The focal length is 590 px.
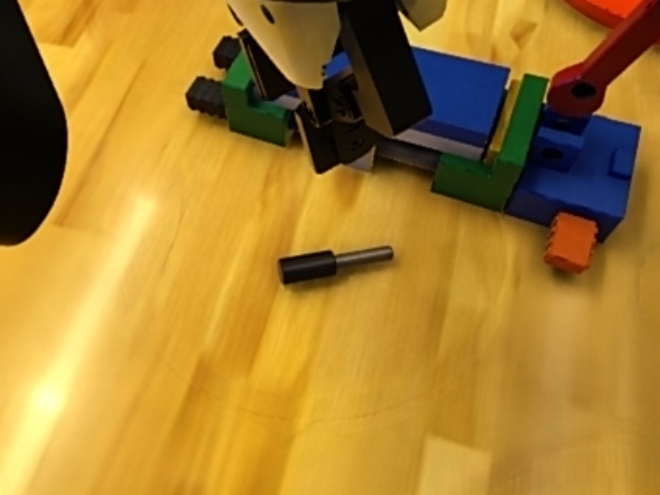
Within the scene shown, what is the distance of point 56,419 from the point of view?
0.345 m

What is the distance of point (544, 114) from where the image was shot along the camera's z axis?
40.3cm

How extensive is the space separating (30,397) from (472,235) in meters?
0.307

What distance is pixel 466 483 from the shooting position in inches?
13.57

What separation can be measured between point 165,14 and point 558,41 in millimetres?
336

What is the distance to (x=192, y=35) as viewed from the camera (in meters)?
0.507

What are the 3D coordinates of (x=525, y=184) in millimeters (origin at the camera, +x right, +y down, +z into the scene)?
(118, -42, 401)

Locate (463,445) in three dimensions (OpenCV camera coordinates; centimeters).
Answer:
(6.9, 11.0, 35.4)

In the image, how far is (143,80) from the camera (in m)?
0.480

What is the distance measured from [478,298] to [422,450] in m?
0.103

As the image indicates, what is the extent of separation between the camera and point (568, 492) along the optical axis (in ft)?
1.135

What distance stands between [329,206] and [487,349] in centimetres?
13.9

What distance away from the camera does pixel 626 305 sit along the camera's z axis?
0.400m

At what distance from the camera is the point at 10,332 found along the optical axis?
0.369m
